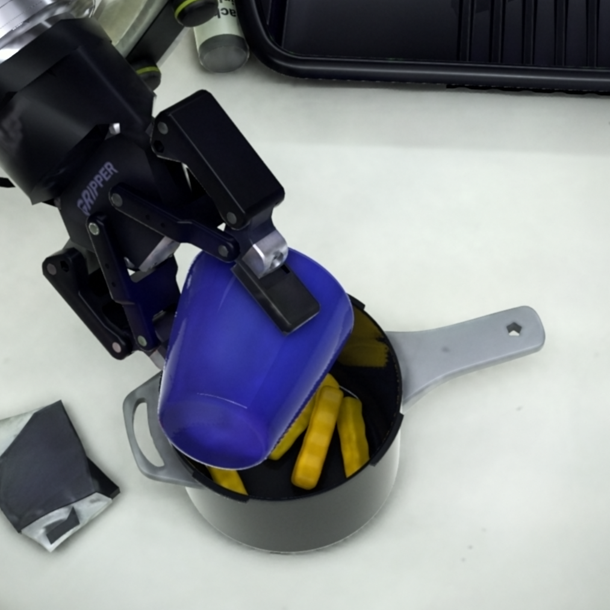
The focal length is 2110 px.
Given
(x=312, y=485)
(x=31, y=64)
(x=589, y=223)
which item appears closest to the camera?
(x=31, y=64)

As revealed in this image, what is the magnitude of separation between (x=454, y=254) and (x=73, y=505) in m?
0.238

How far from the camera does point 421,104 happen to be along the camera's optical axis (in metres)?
1.147

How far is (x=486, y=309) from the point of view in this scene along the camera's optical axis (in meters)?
1.086

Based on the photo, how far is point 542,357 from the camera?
1.071m

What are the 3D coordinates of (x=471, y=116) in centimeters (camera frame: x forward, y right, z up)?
(114.2, 9.0, 10.2)

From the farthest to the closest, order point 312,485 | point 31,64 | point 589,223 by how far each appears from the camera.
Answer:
point 589,223 > point 312,485 > point 31,64

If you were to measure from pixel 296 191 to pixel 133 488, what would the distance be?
188 millimetres

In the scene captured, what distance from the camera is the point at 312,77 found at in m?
1.127

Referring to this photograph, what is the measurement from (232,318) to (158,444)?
0.112m

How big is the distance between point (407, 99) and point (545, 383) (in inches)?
7.31

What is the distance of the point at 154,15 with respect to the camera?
0.969m

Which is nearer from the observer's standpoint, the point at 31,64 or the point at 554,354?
the point at 31,64

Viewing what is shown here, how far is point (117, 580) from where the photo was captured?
3.365 feet

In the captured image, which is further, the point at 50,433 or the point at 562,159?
the point at 562,159

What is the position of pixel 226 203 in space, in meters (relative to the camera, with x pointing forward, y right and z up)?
(0.872, -0.033, 0.042)

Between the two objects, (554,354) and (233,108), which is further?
(233,108)

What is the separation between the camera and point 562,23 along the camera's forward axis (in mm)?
1163

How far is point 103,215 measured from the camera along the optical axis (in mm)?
928

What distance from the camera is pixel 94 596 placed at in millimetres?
1022

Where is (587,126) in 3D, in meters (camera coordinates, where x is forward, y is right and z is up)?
(1.135, 0.152, 0.096)

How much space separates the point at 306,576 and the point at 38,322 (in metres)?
0.200

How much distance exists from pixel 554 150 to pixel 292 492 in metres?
0.241
